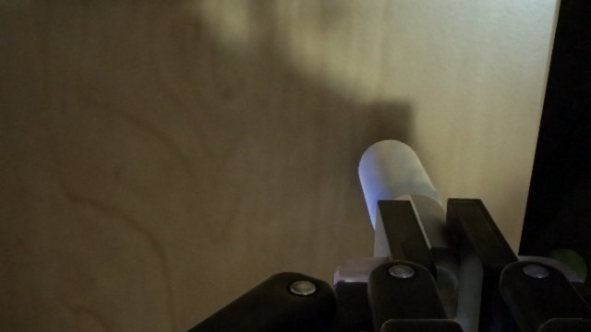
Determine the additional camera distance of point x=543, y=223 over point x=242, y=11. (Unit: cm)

81.8 cm

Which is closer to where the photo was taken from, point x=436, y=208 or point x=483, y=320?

Point x=483, y=320

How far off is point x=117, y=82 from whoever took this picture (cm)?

24.5 cm

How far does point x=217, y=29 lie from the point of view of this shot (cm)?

23.9 cm

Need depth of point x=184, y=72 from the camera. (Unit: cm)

24.4 cm

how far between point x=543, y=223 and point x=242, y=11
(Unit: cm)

91.9 cm

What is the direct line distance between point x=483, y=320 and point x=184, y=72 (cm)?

14.6 cm

